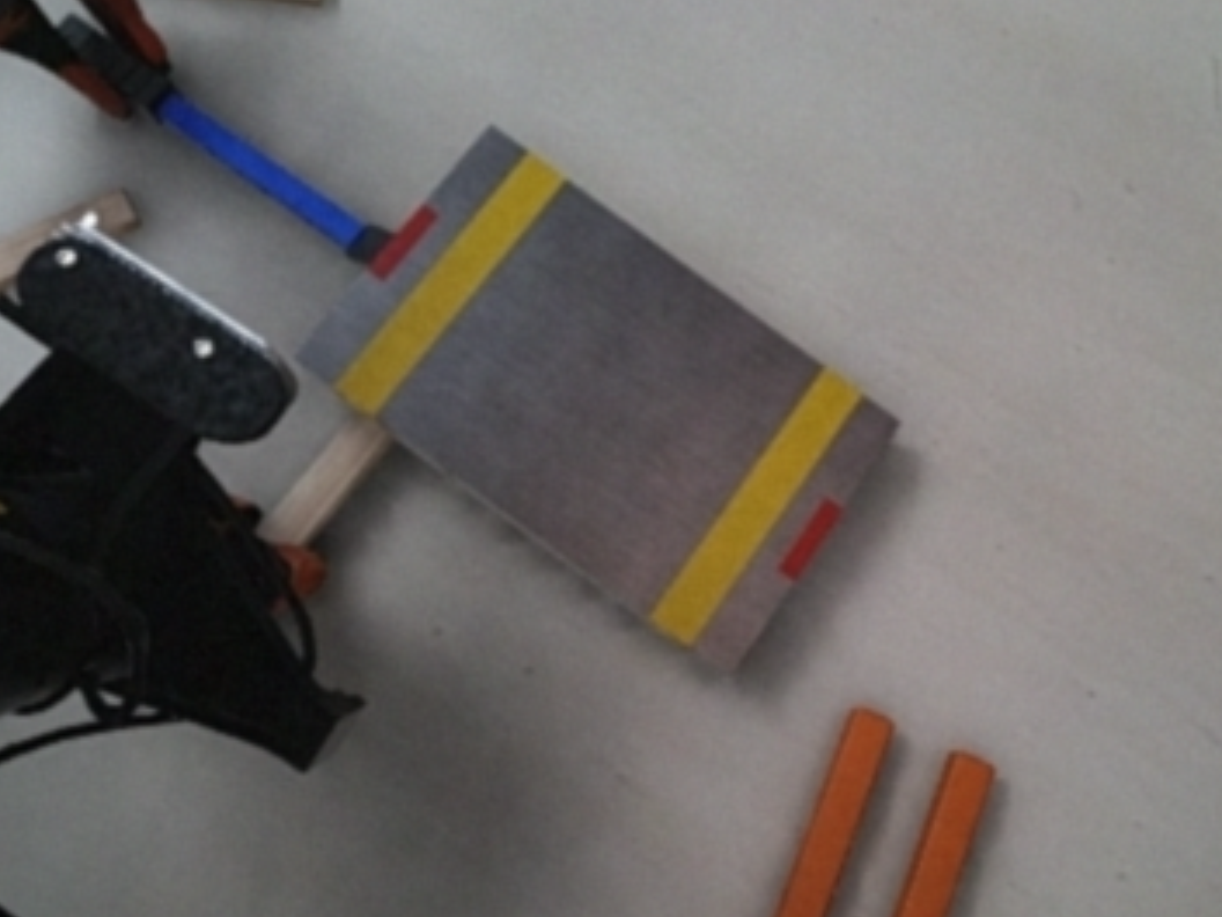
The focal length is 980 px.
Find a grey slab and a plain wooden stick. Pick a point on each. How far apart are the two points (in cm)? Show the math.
Grey slab: at (640, 453), depth ≈ 37.0 cm
Plain wooden stick: at (359, 456), depth ≈ 38.4 cm
Gap across the image ≈ 11.0 cm
Depth gap = 38.4 − 37.0 = 1.4 cm
Total distance = √(gap across the image² + depth gap²) = √(11.0² + 1.4²) = 11.1 cm
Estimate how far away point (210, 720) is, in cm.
28.7
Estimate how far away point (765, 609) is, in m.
0.36
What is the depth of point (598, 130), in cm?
44.1
